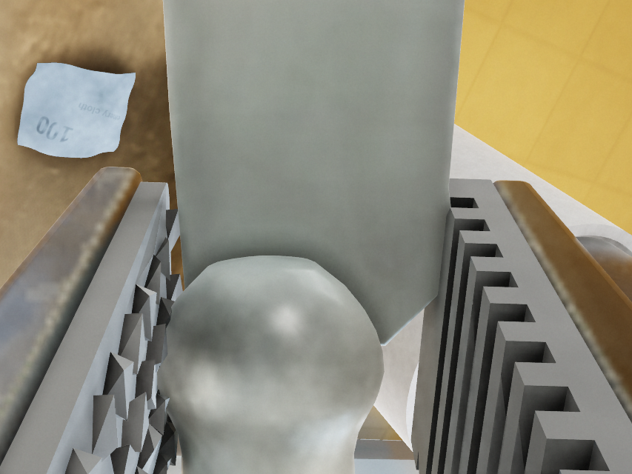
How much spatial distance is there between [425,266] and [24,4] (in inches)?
14.82

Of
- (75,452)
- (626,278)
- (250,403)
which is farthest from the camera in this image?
(626,278)

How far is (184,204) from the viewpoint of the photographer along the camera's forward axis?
6.1cm

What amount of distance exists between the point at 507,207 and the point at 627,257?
44.0 cm

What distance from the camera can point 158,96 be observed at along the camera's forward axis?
1.468 ft

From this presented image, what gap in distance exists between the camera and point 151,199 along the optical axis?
0.202ft

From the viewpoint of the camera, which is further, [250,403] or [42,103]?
[42,103]

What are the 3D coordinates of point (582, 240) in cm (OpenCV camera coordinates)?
(14.5, 0.2, 47.8)

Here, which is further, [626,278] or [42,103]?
[626,278]

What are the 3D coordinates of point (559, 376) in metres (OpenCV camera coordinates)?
(0.011, 0.007, 0.041)

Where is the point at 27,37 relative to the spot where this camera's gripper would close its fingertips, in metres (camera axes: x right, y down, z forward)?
(-0.133, -0.099, 0.332)

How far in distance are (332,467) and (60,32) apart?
38.2 centimetres

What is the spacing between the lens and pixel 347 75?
0.06 m

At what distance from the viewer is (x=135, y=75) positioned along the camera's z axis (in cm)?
43.6

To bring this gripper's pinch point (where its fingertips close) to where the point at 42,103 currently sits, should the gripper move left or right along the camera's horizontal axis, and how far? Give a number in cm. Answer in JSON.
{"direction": "left", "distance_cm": 13.0}

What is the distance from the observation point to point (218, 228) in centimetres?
6.2

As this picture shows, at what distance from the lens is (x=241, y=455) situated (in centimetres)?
6.3

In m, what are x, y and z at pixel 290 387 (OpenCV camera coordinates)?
(-0.002, 0.010, 0.060)

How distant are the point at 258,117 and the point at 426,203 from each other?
1.3cm

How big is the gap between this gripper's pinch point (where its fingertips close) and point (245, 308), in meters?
0.01

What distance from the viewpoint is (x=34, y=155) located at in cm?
43.2

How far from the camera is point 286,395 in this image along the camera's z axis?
6.1cm

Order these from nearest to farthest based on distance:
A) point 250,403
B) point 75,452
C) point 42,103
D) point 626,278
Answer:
point 75,452
point 250,403
point 42,103
point 626,278

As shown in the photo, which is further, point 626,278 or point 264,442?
point 626,278

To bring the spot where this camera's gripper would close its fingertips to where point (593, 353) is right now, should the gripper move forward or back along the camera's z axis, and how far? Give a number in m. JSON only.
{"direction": "back", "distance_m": 0.027}

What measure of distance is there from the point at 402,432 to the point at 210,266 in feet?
1.48
